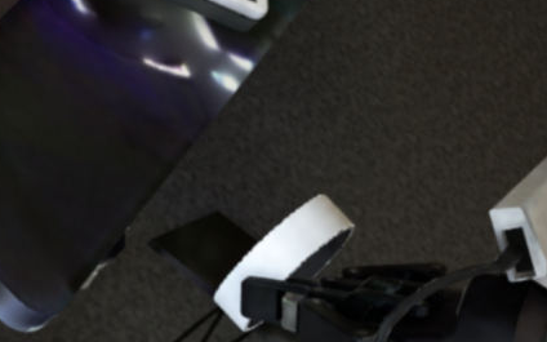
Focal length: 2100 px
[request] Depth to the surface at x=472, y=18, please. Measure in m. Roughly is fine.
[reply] Roughly 3.0 m.
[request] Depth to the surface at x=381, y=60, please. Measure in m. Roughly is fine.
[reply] Roughly 2.8 m.
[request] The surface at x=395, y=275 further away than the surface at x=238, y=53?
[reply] No.
